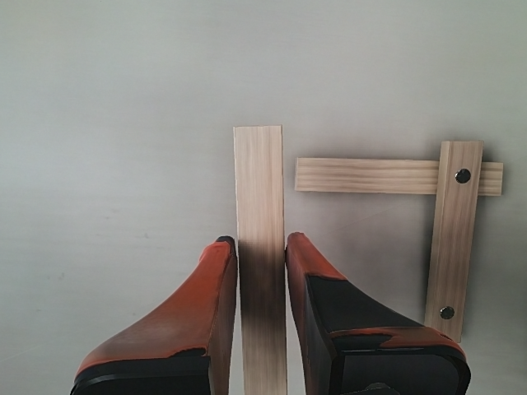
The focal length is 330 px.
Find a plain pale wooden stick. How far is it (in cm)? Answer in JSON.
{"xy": [269, 298], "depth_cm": 12.4}
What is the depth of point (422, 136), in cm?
17.7
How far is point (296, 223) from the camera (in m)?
0.18
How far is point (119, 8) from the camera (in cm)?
17.2
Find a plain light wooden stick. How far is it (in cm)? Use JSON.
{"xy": [363, 178], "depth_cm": 17.1}
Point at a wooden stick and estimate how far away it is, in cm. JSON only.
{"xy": [450, 252], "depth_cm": 17.0}
